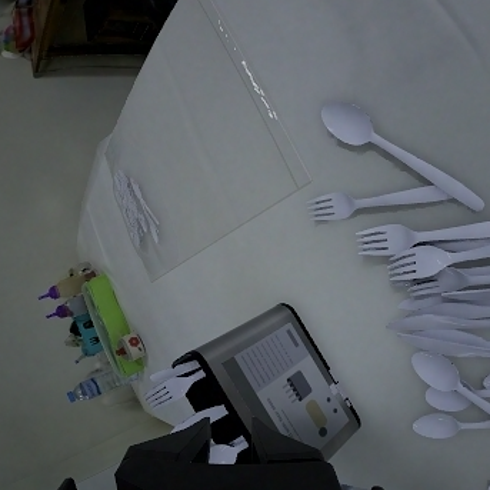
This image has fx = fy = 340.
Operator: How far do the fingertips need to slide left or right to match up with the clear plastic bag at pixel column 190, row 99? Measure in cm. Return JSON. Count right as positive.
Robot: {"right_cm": -6.1}
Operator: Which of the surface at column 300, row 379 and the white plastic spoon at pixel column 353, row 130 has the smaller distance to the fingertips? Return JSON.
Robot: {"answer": "surface at column 300, row 379"}
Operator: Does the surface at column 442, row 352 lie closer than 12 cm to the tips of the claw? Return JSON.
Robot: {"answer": false}
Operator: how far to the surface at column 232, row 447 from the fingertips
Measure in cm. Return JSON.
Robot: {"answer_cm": 17.3}
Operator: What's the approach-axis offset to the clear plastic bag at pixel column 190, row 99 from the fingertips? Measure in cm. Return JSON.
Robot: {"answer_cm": 25.0}
